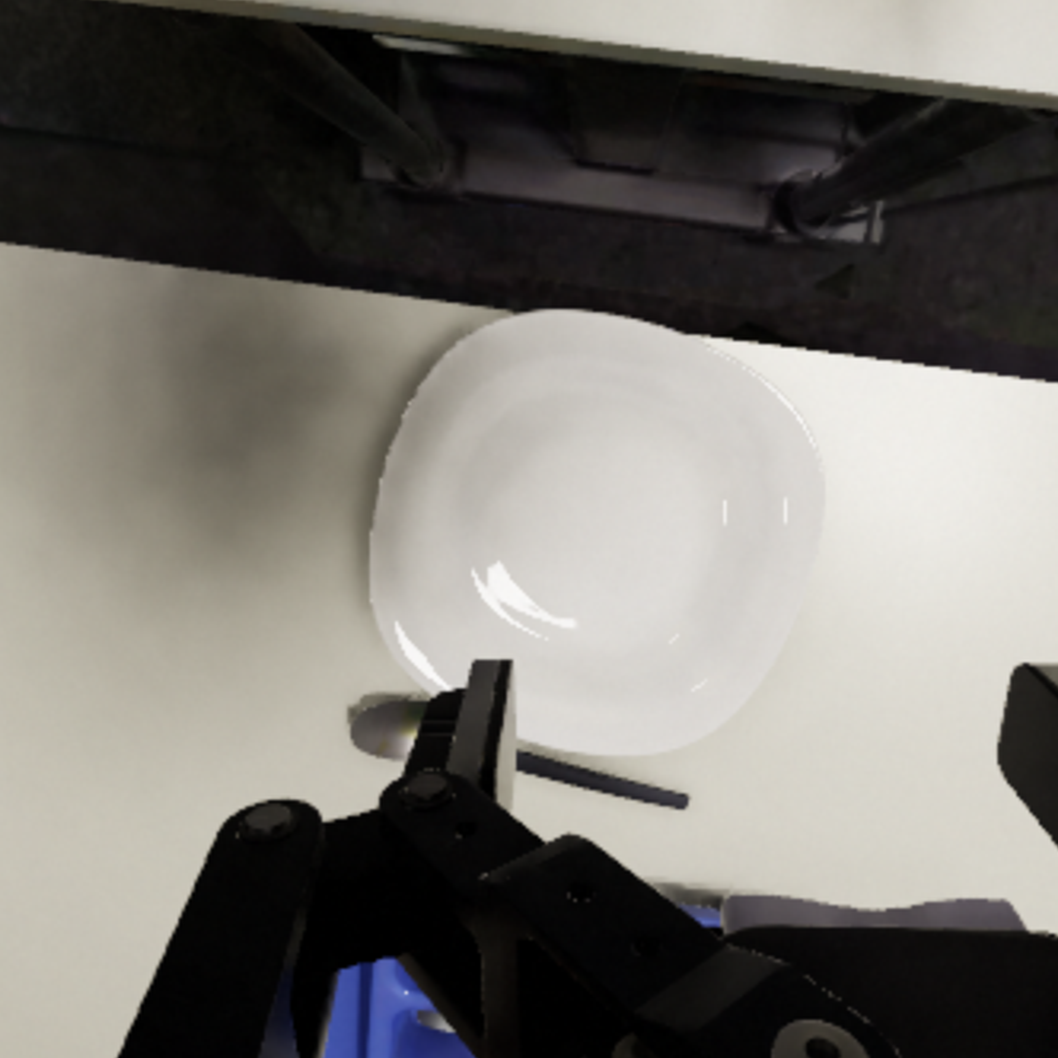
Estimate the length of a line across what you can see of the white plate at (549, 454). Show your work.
Physical span ≈ 21.0 cm
Edges: (385, 464), (802, 603)
Span in pixels = √((802 − 385)² + (603 − 464)²) = 440 px
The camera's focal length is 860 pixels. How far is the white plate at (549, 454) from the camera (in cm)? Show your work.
Depth = focal length × physical span / span in pixels = 860 × 21.0 / 440 = 41.0 cm
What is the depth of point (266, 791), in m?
0.505
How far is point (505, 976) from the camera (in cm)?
8.8
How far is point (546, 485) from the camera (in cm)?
44.1
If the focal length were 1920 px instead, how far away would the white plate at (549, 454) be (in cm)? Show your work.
Depth = focal length × physical span / span in pixels = 1920 × 21.0 / 440 = 91.6 cm
